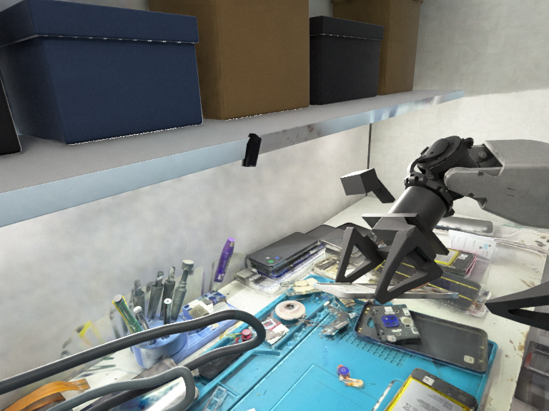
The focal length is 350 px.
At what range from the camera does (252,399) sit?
1.364ft

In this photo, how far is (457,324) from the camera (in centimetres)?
50.7

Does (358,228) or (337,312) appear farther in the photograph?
(358,228)

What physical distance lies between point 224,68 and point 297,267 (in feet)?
1.322

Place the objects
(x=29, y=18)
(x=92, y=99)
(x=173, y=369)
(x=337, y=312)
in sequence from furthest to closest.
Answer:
(x=337, y=312) > (x=92, y=99) > (x=29, y=18) > (x=173, y=369)

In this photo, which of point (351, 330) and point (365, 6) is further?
point (365, 6)

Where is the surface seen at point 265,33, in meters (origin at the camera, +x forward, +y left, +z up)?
(0.420, 0.011, 0.207)

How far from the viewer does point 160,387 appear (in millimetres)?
411

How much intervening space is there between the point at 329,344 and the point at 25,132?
0.448m

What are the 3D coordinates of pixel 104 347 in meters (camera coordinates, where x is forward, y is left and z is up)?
(0.212, 0.103, -0.087)

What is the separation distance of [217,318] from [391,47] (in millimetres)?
651

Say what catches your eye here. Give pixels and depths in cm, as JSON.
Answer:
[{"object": "round spool", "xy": [281, 311], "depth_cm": 54.0}, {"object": "dark grey phone back cover", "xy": [437, 340], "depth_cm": 48.8}, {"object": "dark grey cable", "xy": [121, 342], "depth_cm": 21.7}]

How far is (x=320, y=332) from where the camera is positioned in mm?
519

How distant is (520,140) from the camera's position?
0.473m

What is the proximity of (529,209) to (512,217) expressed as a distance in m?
0.021

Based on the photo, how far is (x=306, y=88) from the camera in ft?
1.648

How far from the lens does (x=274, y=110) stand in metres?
0.460

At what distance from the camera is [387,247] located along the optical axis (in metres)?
0.466
